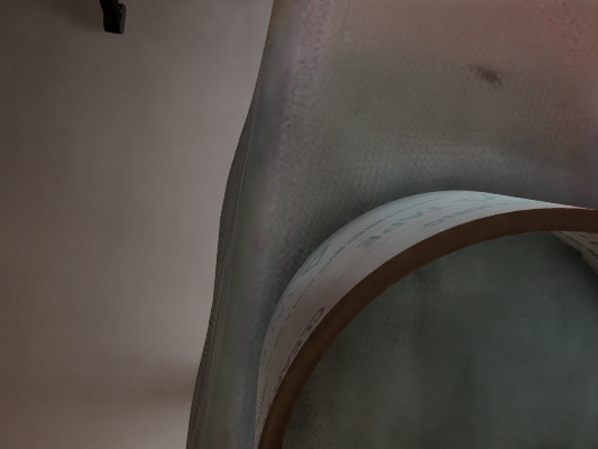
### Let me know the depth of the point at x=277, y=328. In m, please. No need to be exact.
It's about 0.13 m away.

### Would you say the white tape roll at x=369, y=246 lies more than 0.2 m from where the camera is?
no

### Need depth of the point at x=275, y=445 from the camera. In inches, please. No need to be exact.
Estimated at 4 in.

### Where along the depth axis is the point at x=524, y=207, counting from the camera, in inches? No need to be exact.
Maybe 4 in.

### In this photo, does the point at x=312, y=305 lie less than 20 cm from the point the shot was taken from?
yes

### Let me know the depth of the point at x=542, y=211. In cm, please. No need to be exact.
I'd estimate 9 cm.

